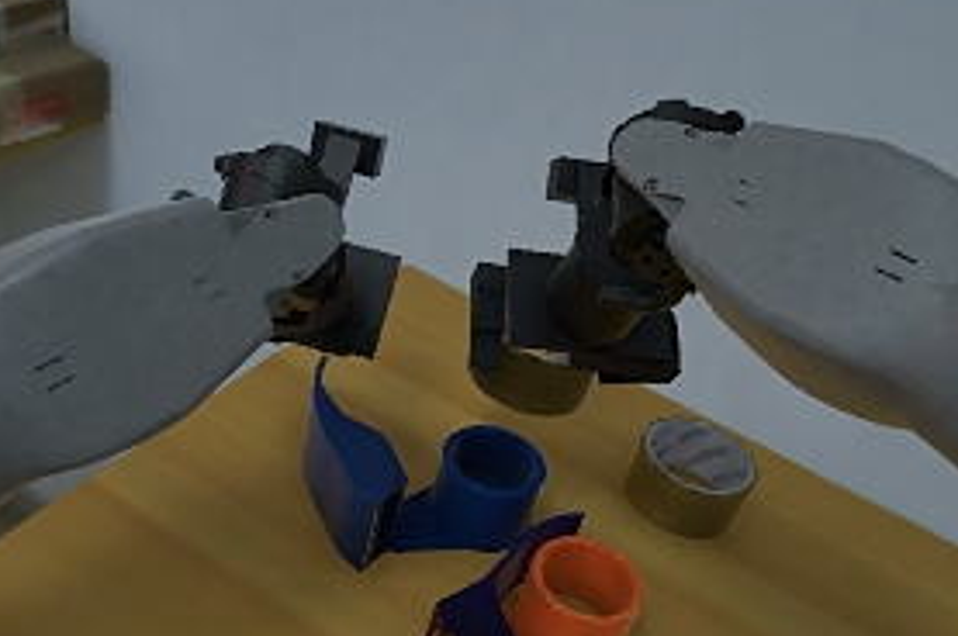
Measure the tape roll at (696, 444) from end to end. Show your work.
Physical span ≈ 8.8 cm
Edge pixels: (633, 449), (743, 504)
Span in the image = √((743 - 633)² + (504 - 449)²) = 123 px
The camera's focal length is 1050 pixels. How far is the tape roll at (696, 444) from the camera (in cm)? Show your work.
Distance from the camera = focal length × physical span / span in the image = 1050 × 8.8 / 123 = 75.1 cm
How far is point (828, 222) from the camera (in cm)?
43.1
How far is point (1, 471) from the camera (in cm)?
41.7
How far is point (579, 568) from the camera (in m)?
0.692
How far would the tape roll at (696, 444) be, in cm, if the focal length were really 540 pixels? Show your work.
Distance from the camera = focal length × physical span / span in the image = 540 × 8.8 / 123 = 38.6 cm
